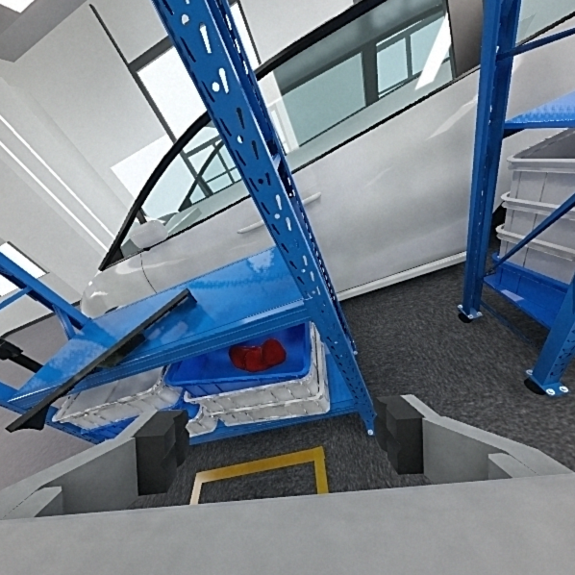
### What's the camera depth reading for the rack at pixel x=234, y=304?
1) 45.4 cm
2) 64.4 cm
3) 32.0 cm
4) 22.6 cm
2

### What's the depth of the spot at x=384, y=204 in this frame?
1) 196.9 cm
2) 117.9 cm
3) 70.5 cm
2

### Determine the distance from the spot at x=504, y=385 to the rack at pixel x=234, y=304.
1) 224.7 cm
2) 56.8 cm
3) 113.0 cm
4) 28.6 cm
3

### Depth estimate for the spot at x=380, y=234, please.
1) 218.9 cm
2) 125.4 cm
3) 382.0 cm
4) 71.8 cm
2

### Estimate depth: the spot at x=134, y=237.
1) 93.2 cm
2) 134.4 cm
2

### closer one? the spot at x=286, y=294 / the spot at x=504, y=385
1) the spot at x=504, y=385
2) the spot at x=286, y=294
2

